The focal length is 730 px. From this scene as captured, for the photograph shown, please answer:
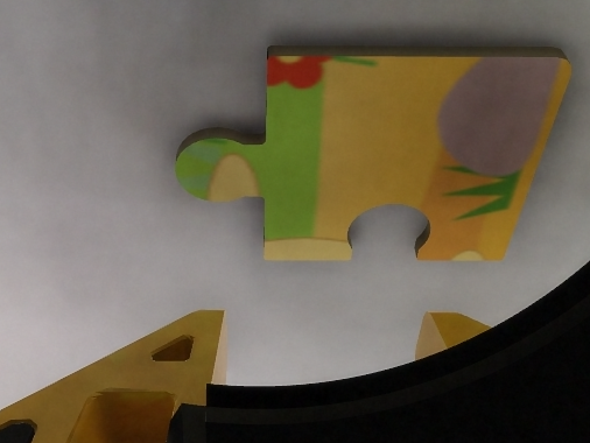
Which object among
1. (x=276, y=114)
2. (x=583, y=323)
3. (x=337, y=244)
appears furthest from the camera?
(x=337, y=244)

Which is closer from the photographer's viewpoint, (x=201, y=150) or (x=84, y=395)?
(x=84, y=395)

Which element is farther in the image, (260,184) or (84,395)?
(260,184)

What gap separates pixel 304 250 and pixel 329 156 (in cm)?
2.2

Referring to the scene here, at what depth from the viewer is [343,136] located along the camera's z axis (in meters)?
0.11

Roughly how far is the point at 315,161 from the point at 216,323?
29 mm

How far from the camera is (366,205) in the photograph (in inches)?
4.75

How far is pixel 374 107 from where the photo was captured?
0.11 m

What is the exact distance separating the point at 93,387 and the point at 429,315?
0.161 feet

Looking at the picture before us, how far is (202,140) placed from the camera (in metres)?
0.11

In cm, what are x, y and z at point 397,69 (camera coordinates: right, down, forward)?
(1.4, -2.1, 10.2)

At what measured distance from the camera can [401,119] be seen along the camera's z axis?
0.11 m

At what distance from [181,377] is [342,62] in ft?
0.15

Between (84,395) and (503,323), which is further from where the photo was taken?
(84,395)

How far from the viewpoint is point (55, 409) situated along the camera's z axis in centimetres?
8.7

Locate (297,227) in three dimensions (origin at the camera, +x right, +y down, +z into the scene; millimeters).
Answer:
(0, 1, 124)

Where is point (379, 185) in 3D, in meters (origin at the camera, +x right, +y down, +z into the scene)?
(0.013, -0.006, 0.117)

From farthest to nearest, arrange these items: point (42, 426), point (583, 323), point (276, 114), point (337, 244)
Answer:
1. point (337, 244)
2. point (276, 114)
3. point (42, 426)
4. point (583, 323)

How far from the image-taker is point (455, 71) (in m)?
0.10

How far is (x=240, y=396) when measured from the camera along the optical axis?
18 millimetres

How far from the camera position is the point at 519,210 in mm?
123
